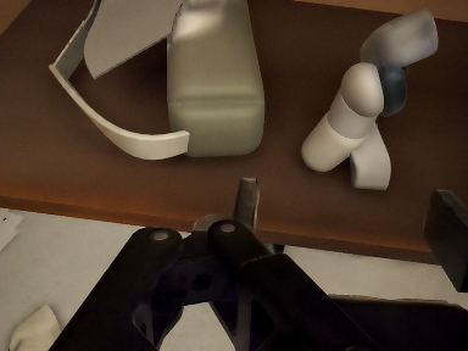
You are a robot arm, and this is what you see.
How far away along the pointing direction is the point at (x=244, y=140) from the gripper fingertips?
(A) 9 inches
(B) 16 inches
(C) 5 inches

C

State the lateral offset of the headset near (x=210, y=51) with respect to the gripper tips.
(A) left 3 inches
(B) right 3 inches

A

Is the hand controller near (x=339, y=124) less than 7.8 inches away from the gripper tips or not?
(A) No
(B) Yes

B

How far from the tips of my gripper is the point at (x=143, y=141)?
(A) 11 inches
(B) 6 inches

B

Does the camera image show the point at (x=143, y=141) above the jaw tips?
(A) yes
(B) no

A

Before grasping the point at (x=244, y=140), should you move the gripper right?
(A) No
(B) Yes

A

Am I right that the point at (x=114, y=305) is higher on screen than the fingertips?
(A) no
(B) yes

A

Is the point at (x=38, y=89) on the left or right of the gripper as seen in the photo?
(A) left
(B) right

A

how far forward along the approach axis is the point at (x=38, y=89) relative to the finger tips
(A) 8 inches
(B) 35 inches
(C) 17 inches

A

